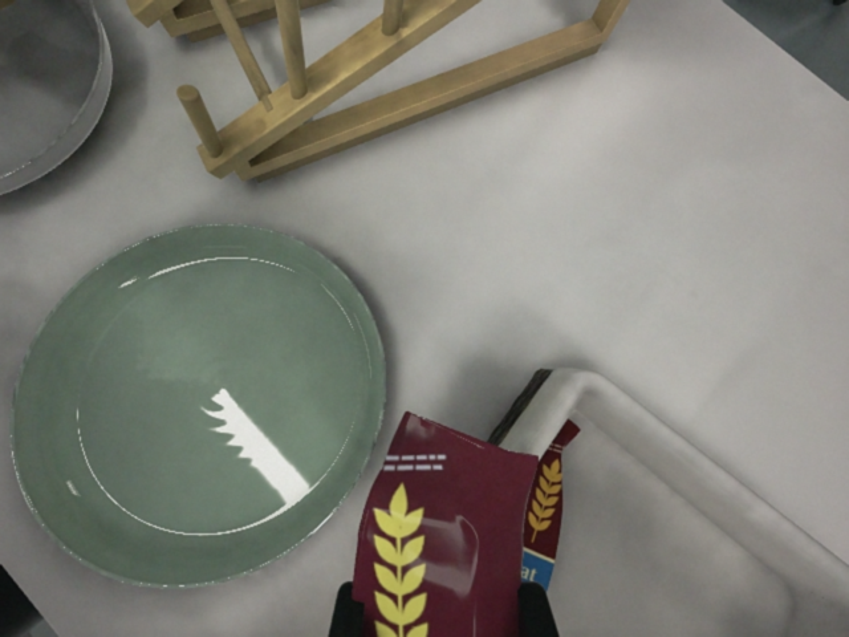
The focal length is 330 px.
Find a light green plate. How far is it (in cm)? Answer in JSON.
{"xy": [147, 408], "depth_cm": 18.1}
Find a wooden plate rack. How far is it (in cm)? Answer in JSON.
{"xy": [260, 147], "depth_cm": 18.7}
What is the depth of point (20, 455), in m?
0.159
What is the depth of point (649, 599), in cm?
18.0
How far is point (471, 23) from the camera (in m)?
0.257
